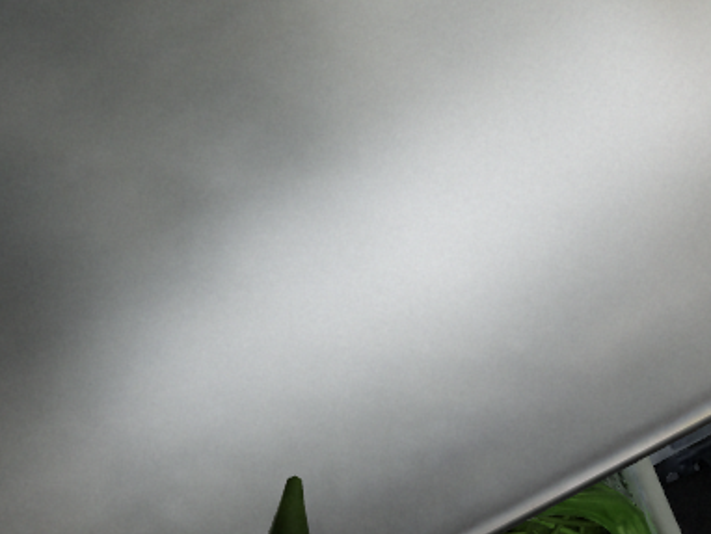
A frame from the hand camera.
**the depth at the surface at 702,298, in inches?**
Approximately 7.3 inches.

**The surface at 695,326 is how far from the camera, in inches?**
Looks like 7.3 inches.

**What's the camera's distance to the surface at 548,421, in inches?**
About 7.2 inches from the camera.

**Is the surface at 536,263 less than 4 inches from the camera? (yes/no)**
No.

**Measure how far the surface at 268,486 and the surface at 92,382 are from each other. Give it in inches.**
The distance is about 1.7 inches.

**What's the depth to the surface at 92,382, in inches?**
The camera is 6.9 inches from the surface at 92,382.

**How much distance separates the camera from the surface at 546,181, in inches?**
The camera is 7.2 inches from the surface at 546,181.

**What's the as-the-crow-flies distance from the surface at 546,181 to the surface at 695,326, in inches?**
Roughly 1.8 inches in a straight line.

